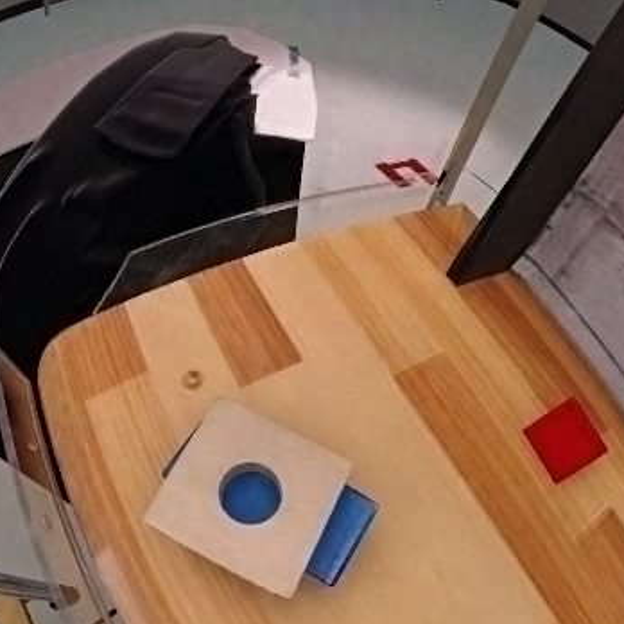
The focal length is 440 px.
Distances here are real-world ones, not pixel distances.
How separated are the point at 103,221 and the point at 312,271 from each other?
0.513ft

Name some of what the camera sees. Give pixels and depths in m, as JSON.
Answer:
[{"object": "wooden square plate", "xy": [293, 537], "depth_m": 0.104}, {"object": "red triangular block", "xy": [569, 452], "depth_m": 0.157}]

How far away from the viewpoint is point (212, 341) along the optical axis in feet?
0.60

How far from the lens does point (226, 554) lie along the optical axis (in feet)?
0.33

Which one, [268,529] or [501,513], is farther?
[501,513]

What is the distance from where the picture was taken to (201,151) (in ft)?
1.02

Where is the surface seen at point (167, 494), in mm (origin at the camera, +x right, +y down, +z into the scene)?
(-41, 47, 108)

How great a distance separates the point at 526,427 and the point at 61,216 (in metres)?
0.30

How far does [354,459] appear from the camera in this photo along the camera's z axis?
158 millimetres

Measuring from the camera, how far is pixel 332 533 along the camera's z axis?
0.11m

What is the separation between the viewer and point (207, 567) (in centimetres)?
12.9

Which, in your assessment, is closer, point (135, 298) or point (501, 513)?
point (501, 513)

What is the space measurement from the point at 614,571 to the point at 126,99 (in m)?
0.45

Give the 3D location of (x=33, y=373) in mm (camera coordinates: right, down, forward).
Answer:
(-225, 35, 307)

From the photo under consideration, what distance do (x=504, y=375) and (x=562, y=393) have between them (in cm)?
3.3

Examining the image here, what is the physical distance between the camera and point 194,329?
18.7cm

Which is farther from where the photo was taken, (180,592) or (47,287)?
(47,287)

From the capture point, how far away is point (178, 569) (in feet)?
0.42
